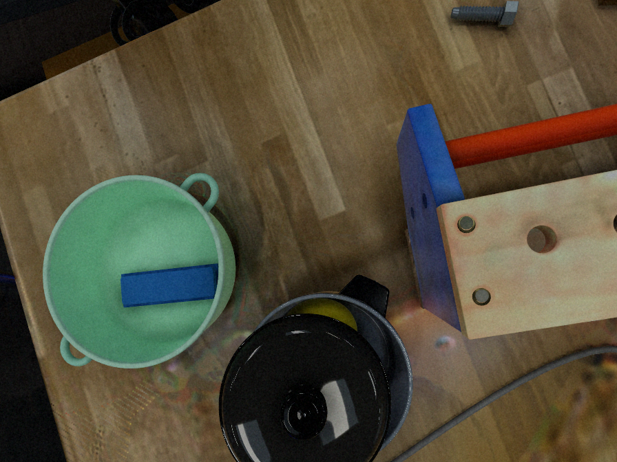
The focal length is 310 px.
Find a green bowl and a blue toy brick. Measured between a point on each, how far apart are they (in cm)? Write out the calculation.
Green bowl: at (172, 227), depth ~ 30.1 cm
Blue toy brick: at (162, 284), depth ~ 28.4 cm
Offset across the image ~ 5.3 cm
Depth offset = 30.1 - 28.4 = 1.7 cm
Total distance = sqrt(offset across the image**2 + depth offset**2) = sqrt(5.3**2 + 1.7**2) = 5.6 cm
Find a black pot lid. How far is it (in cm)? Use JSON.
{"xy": [317, 399], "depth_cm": 19.2}
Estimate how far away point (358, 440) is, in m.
0.204
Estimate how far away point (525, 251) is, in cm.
15.5
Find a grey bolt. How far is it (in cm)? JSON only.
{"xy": [476, 12], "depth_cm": 27.0}
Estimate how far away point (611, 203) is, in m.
0.151
